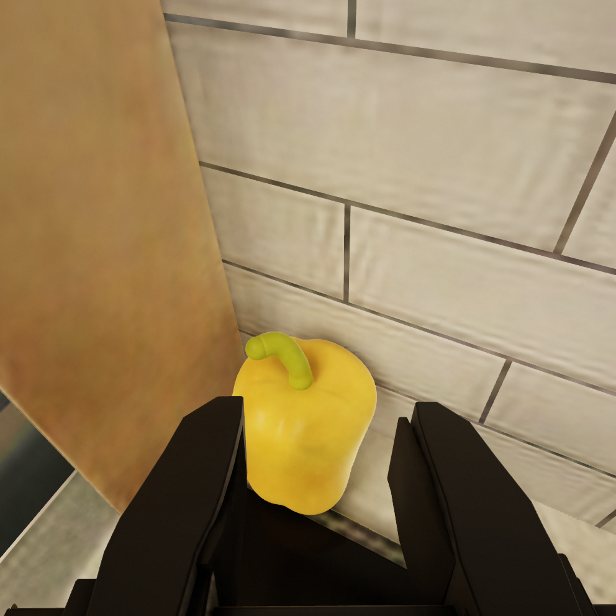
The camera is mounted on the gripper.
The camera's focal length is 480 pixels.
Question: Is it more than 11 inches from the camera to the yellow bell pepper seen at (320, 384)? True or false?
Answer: false

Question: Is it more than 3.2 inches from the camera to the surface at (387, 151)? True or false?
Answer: true

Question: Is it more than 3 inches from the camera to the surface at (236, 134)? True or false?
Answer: true

